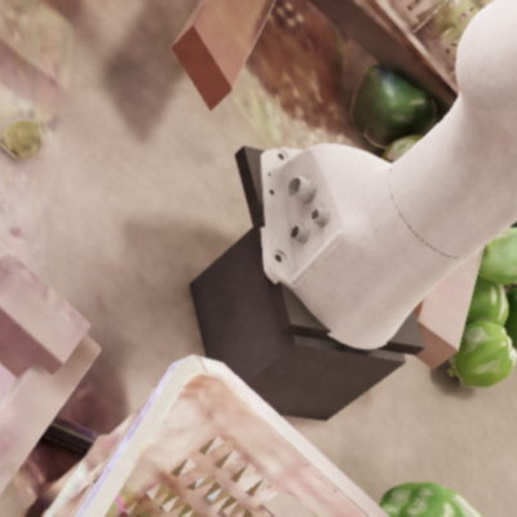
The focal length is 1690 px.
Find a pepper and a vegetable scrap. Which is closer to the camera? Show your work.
Pepper: at (378, 100), depth ≈ 199.3 cm
Vegetable scrap: at (14, 137), depth ≈ 166.7 cm
Depths: 166.7 < 199.3
Answer: vegetable scrap
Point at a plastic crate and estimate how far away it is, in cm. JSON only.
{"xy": [235, 414], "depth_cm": 125.3}
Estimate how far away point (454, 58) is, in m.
1.988
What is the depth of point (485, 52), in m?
1.333
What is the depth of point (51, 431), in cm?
149.2
